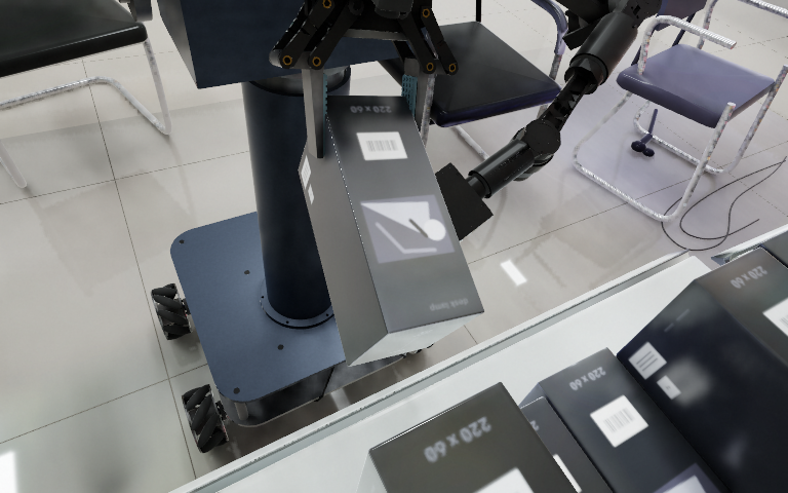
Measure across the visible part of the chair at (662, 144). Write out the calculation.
Physical span ≈ 64.6 cm
Opposite edges: (628, 203), (726, 38)
Apparent span = √((726 − 628)² + (203 − 38)²) = 192 px
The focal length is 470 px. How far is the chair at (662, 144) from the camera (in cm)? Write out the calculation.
Distance = focal length × physical span / apparent span = 470 × 64.6 / 192 = 158.1 cm
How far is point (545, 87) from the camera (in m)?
1.474
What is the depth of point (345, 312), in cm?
36.1
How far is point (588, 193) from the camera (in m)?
1.909
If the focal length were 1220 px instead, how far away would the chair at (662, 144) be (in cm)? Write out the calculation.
Distance = focal length × physical span / apparent span = 1220 × 64.6 / 192 = 410.5 cm
